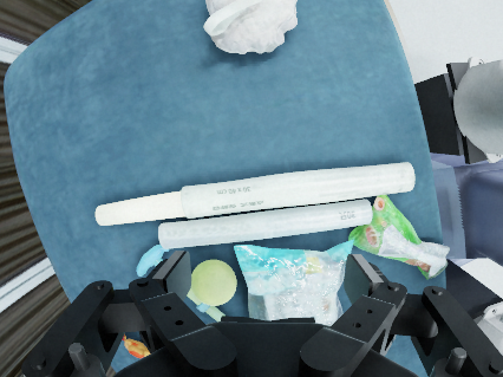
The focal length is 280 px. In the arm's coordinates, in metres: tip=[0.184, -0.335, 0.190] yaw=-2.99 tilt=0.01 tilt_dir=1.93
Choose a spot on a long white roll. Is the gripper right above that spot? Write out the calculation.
Long white roll: at (243, 197)
Going straight down, the gripper lands at: (268, 196)
Error right in the image: about -0.033 m
Error up in the image: about -0.003 m
Image right, in the arm's axes = (cos(yaw), sin(yaw)) = (cos(-2.99), sin(-2.99)) = (-0.989, -0.151)
Image up, in the arm's axes = (-sin(yaw), cos(yaw)) = (0.151, -0.989)
Move = error right * image right + error up * image up = -0.033 * (-0.989, -0.151) + (-0.003) * (0.151, -0.989) = (0.032, 0.008) m
Goal = tip + move = (0.184, -0.335) + (0.032, 0.008) = (0.216, -0.327) m
Distance to move = sqrt(0.032^2 + 0.008^2) = 0.033 m
Lined up (within 0.02 m)? 0.033 >= 0.02, so no
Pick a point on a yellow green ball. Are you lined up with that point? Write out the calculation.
Yellow green ball: at (215, 292)
Going straight down, the gripper lands at: (268, 196)
Error right in the image: about -0.070 m
Error up in the image: about -0.126 m
Image right, in the arm's axes = (cos(yaw), sin(yaw)) = (cos(-2.99), sin(-2.99)) = (-0.989, -0.151)
Image up, in the arm's axes = (-sin(yaw), cos(yaw)) = (0.151, -0.989)
Move = error right * image right + error up * image up = -0.070 * (-0.989, -0.151) + (-0.126) * (0.151, -0.989) = (0.050, 0.135) m
Goal = tip + move = (0.184, -0.335) + (0.050, 0.135) = (0.234, -0.200) m
Distance to move = sqrt(0.050^2 + 0.135^2) = 0.144 m
Lined up (within 0.02 m)? 0.144 >= 0.02, so no
